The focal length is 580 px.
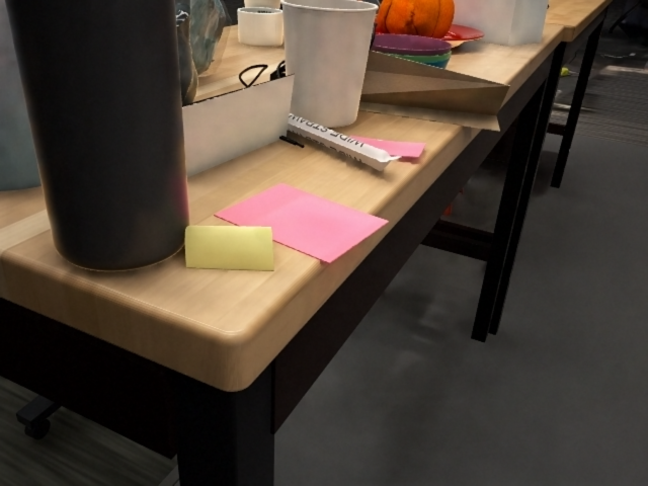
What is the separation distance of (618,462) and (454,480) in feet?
1.487

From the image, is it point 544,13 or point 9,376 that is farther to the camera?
point 544,13

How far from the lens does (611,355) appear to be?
74.56 inches

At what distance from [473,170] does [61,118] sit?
651 mm

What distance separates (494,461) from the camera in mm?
1500

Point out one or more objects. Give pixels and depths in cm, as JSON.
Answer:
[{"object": "whitish-grey rectangular panel", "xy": [213, 133], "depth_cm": 47.9}, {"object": "wrapped straw", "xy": [331, 142], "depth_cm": 53.5}, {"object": "purple bowl", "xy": [425, 48], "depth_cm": 78.8}, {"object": "small white mug", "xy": [269, 25], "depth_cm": 98.6}, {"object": "yellow note", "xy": [230, 249], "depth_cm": 35.4}, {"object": "pink sticky note", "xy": [294, 211], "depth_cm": 42.7}]

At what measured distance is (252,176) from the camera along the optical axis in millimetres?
484

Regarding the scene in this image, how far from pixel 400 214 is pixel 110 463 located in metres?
1.257

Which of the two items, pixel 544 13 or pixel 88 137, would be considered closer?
pixel 88 137

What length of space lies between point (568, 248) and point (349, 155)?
7.415 ft

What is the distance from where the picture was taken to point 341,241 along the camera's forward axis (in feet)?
1.277

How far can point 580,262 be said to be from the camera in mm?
2420

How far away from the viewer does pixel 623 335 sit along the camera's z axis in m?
1.992

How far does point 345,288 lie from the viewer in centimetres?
45.0

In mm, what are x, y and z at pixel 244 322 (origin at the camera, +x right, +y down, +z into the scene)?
(-42, 42, 306)

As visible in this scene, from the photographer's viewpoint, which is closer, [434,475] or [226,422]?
[226,422]

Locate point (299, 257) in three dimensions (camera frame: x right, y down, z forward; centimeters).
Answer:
(-1.6, 0.9, 36.9)

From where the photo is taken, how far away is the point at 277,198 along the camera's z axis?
0.444m
